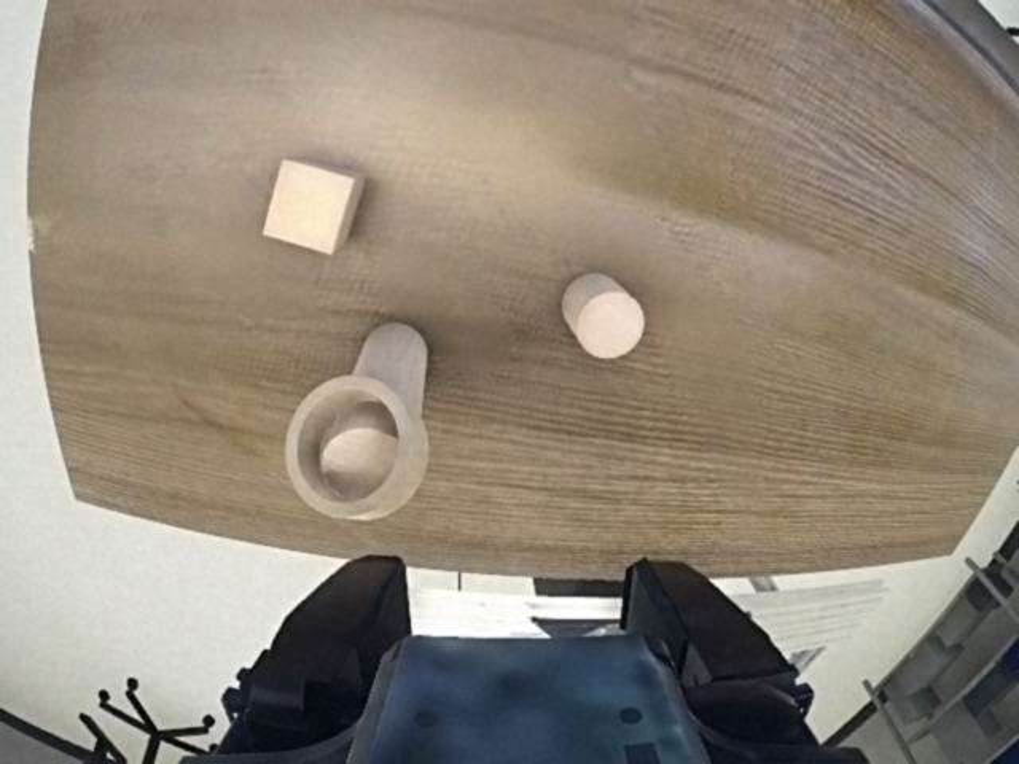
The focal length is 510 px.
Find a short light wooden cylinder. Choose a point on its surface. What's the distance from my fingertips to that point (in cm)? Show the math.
Where the fingertips would meet: pixel (517, 601), depth: about 11.2 cm
Short light wooden cylinder: pixel (612, 312), depth: about 20.1 cm
Ahead = object depth - fingertip depth = 20.1 - 11.2 = 8.9 cm
Right of the fingertips: about 3.9 cm
Down from the fingertips: about -7.9 cm
Distance = sqrt(ahead^2 + right^2 + down^2) = sqrt(8.9^2 + 3.9^2 + (-7.9)^2) = 12.5 cm
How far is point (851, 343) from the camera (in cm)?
25.5
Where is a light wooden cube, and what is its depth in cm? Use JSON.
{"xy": [324, 201], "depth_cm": 17.1}
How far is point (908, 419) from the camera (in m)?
0.290
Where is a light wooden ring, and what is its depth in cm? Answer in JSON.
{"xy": [409, 425], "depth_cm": 13.7}
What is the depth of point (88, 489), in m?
0.246
